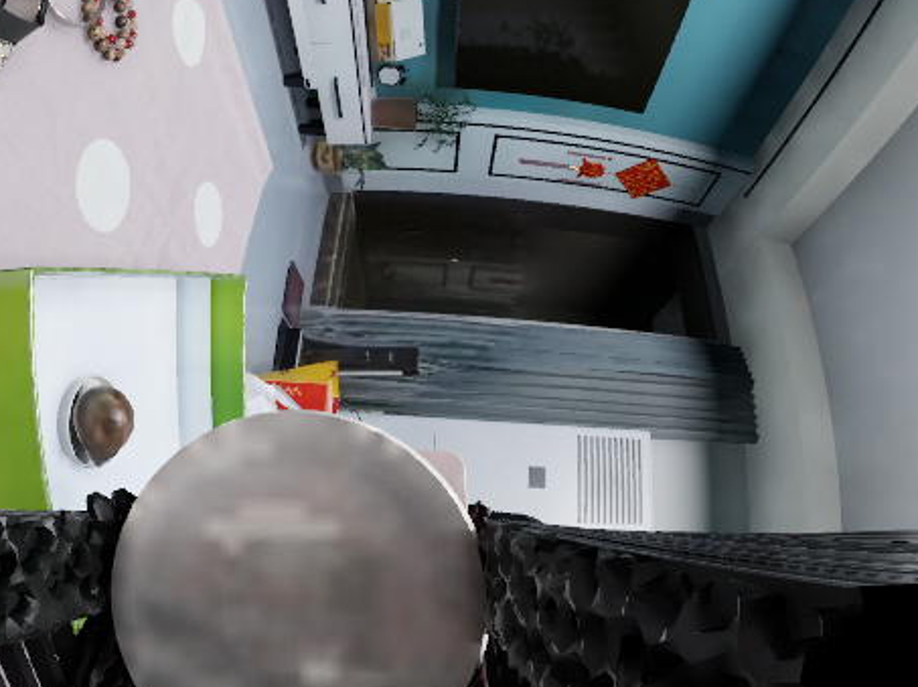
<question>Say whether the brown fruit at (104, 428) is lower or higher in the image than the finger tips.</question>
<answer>The brown fruit at (104, 428) is higher in the image.</answer>
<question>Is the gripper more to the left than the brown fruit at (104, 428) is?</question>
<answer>no</answer>
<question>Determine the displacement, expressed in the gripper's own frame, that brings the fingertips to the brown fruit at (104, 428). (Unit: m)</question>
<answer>You'd move 0.173 m to the left, 0.035 m down and 0.214 m forward.</answer>
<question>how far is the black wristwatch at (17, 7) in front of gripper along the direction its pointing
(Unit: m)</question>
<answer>0.131 m forward.</answer>
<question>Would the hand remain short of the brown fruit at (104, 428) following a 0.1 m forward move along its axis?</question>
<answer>yes</answer>
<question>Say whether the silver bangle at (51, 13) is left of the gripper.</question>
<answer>yes</answer>
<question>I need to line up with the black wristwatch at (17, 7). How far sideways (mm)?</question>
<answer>That's 188 mm to the left.</answer>
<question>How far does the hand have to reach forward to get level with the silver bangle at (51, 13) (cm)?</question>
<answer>About 17.0 cm, forward only.</answer>
